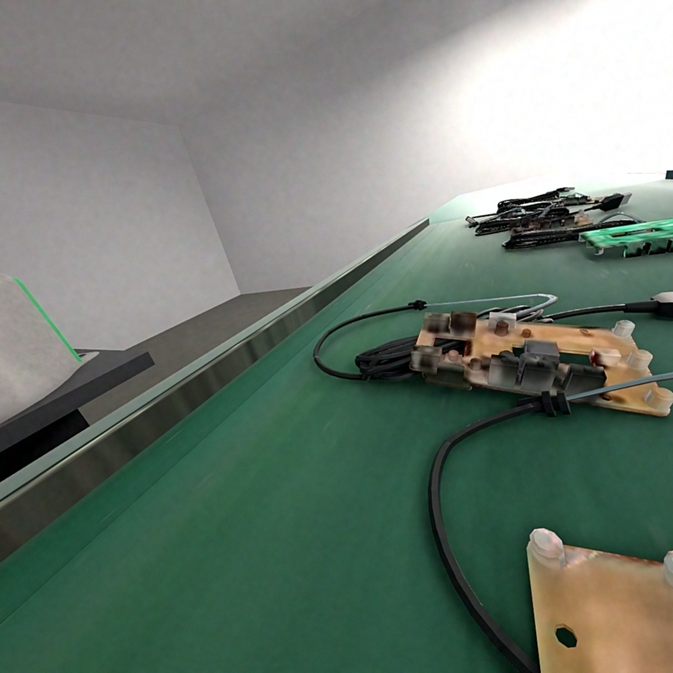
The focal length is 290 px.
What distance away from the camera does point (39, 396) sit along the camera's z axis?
7.15 inches

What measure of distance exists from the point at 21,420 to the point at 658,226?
0.435 m

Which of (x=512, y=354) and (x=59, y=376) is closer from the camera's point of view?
(x=512, y=354)

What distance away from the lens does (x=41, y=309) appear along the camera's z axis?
216mm

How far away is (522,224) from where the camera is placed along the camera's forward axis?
0.355m

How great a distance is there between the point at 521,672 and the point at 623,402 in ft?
0.259

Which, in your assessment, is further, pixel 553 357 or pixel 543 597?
pixel 553 357

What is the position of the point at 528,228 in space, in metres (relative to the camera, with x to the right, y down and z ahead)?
(0.222, -0.125, 0.332)

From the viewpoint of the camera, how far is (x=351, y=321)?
0.199 m

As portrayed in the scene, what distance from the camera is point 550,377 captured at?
0.091 m

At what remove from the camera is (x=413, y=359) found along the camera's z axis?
116mm

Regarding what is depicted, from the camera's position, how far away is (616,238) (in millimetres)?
208

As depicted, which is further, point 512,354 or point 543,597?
point 512,354

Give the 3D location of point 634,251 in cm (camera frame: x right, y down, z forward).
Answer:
(20.6, -5.9, 19.8)

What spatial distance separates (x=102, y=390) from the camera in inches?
7.78

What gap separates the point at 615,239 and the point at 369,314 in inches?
7.34

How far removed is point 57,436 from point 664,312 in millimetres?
382
